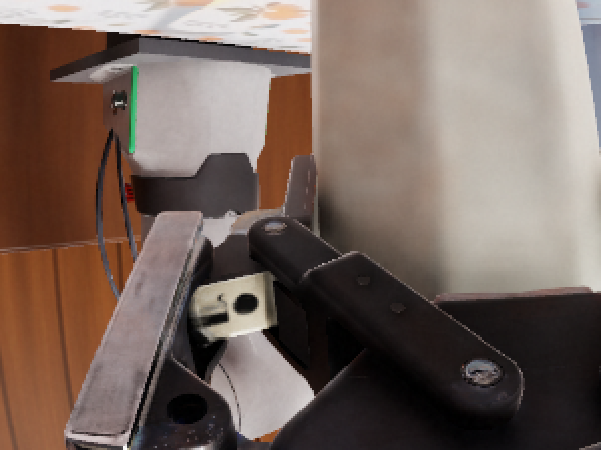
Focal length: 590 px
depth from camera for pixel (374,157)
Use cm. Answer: Roughly 12.5cm
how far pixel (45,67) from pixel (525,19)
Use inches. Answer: Roughly 34.2in
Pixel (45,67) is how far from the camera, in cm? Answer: Roughly 83.2cm
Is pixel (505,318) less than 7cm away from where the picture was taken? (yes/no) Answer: No
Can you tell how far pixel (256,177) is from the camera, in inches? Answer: Roughly 21.0in
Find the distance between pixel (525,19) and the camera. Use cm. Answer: Roughly 11.3cm
